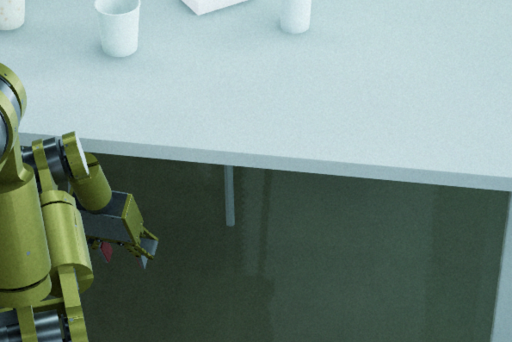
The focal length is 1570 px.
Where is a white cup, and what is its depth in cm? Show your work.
Pixel: (121, 15)
Opposite edges: (98, 24), (138, 24)
Size in pixels = 138 − 98 = 40 px
Physical size ≈ 6.2 cm
Depth = focal length × physical size ÷ size in pixels = 1570 × 6.2 ÷ 40 = 243.3 cm
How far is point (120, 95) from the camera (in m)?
2.35
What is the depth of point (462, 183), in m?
2.19
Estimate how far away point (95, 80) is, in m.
2.38
